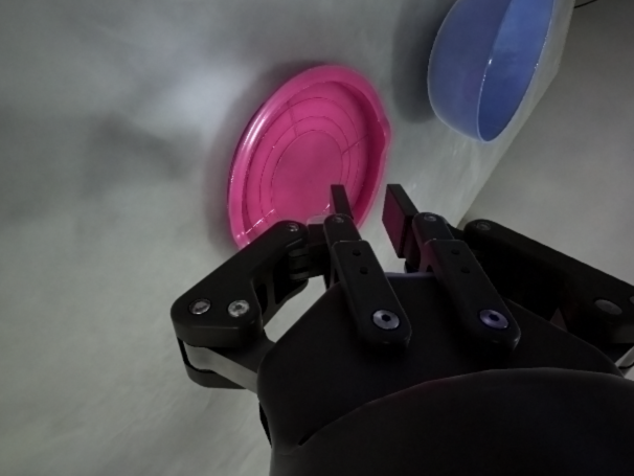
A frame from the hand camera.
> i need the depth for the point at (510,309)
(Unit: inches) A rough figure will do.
approximately 3 in
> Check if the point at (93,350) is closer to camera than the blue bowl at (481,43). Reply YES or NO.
YES
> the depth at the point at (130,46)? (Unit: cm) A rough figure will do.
approximately 15 cm
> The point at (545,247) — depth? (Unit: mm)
approximately 109 mm
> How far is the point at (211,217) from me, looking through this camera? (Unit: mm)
approximately 215 mm
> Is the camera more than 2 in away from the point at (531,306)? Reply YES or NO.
YES
